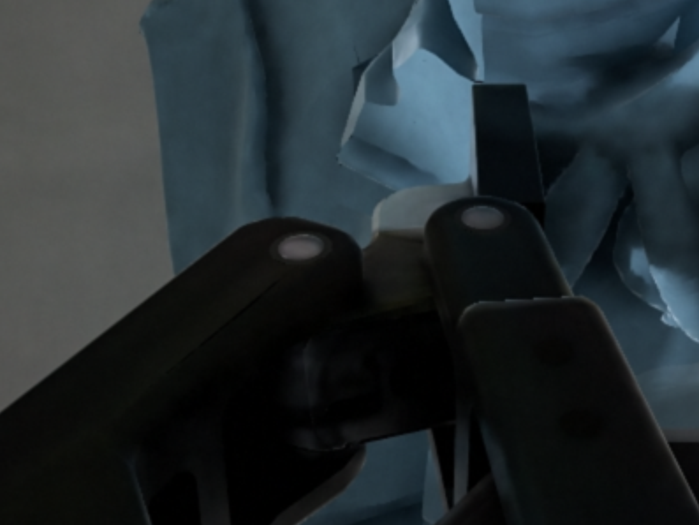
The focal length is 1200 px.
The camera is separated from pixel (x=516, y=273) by 111 millimeters.
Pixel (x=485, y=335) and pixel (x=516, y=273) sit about 17 millimeters from each other.
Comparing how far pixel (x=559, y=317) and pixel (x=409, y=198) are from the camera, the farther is pixel (x=409, y=198).
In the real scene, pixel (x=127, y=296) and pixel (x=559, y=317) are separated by 333 millimeters, point to point.
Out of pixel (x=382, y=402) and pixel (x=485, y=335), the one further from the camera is pixel (x=382, y=402).
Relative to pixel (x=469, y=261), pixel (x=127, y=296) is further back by 304 millimeters.
